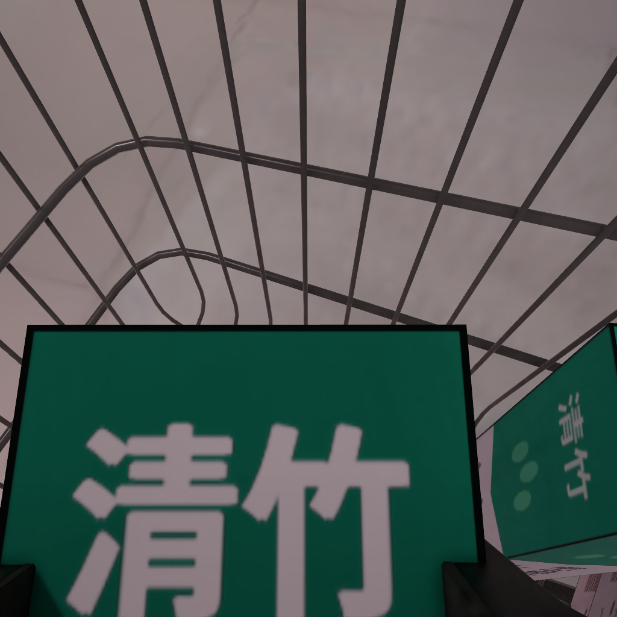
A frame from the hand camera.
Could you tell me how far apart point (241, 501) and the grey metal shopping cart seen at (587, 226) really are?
0.175 m.
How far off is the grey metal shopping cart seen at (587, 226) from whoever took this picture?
0.211 m.
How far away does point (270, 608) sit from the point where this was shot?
0.069 m.
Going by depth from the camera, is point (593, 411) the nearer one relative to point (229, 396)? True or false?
False.
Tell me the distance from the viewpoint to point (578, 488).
0.166 m.
